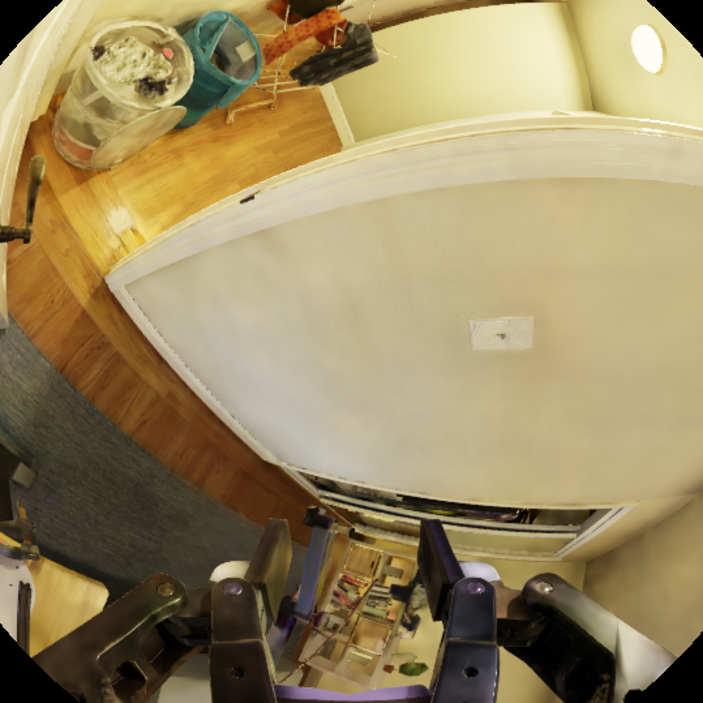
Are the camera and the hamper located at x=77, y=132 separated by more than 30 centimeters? yes
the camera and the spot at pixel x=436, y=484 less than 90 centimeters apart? no
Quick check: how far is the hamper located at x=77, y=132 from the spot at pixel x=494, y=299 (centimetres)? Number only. 143.5
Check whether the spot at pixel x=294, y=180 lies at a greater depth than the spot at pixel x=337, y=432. no
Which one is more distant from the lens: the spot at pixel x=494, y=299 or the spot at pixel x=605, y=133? spot at pixel x=494, y=299
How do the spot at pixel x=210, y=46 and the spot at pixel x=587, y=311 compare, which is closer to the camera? spot at pixel x=587, y=311
